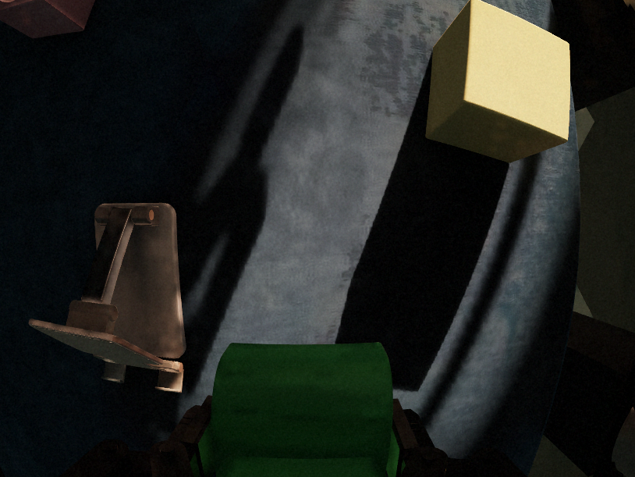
1. which of the yellow cube at <497, 98> and the point at <250, 445> does the camera see from farther away
the yellow cube at <497, 98>
2. Quick sanity check: the stand at <140, 276> more than 110 mm out from the camera?
yes
3. So how far away from us is the point at <217, 1> in this picture?
roughly 211 mm
4. how far is it the point at <23, 48> to the yellow cube at <497, 98>
roughly 413 mm
5. Calculate the distance from the point at <258, 94> to the stand at <140, 276>.
roughly 152 mm
6. Camera distance of the point at <23, 48>?
roughly 211 mm
7. How far is the point at <4, 436> located from the point at <516, 404>?
roughly 554 mm
8. Q: distance between the point at <333, 161> and the point at <217, 1>?
roughly 160 mm
